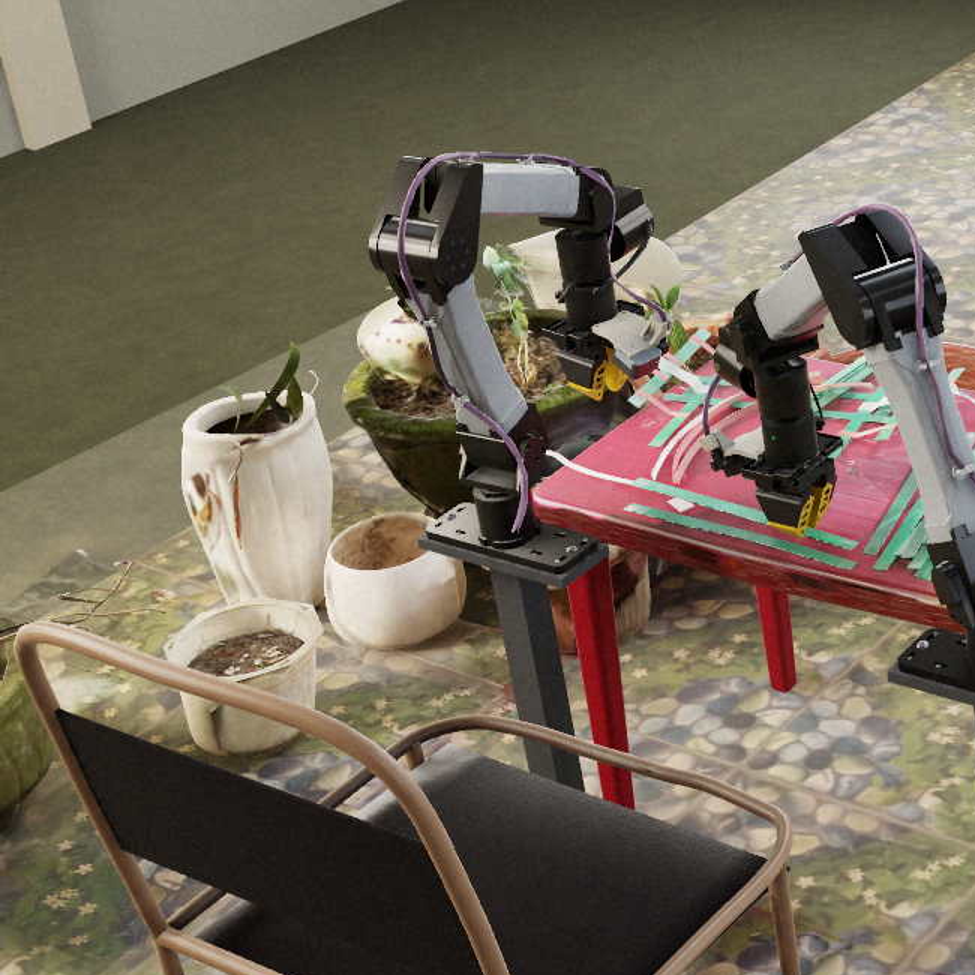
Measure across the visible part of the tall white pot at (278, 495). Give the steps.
Real span ≈ 21.5 cm
Opposite edges: (186, 504), (331, 466)
Apparent span = √((331 − 186)² + (504 − 466)²) = 150 px
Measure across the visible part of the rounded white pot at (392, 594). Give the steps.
Real span ≈ 20.0 cm
Opposite edges: (325, 594), (463, 566)
Apparent span = √((463 − 325)² + (594 − 566)²) = 141 px
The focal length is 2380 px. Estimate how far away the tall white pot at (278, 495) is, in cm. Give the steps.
Distance from the camera = focal length × real span ÷ apparent span = 2380 × 21.5 ÷ 150 = 341.1 cm
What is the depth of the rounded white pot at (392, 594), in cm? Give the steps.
Distance from the camera = focal length × real span ÷ apparent span = 2380 × 20.0 ÷ 141 = 337.6 cm
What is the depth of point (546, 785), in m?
2.54
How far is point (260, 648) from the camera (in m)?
3.25
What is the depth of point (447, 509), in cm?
360.8
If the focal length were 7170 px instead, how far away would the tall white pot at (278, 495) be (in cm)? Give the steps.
Distance from the camera = focal length × real span ÷ apparent span = 7170 × 21.5 ÷ 150 = 1027.7 cm
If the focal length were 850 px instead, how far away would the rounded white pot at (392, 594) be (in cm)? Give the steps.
Distance from the camera = focal length × real span ÷ apparent span = 850 × 20.0 ÷ 141 = 120.6 cm
